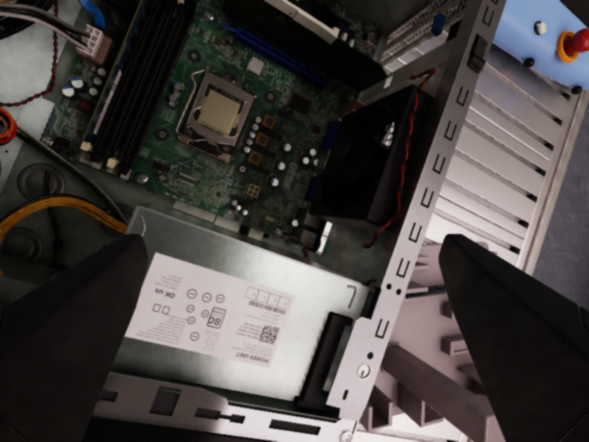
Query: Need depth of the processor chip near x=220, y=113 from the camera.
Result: The depth of the processor chip near x=220, y=113 is 302 millimetres.
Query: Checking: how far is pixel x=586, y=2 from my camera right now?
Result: From the viewpoint of this photo, pixel x=586, y=2 is 429 millimetres away.
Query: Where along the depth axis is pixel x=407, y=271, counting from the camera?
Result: The scene depth at pixel x=407, y=271 is 201 millimetres.
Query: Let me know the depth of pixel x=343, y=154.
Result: The depth of pixel x=343, y=154 is 296 millimetres.
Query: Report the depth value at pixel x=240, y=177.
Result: The image puts pixel x=240, y=177 at a depth of 320 millimetres.
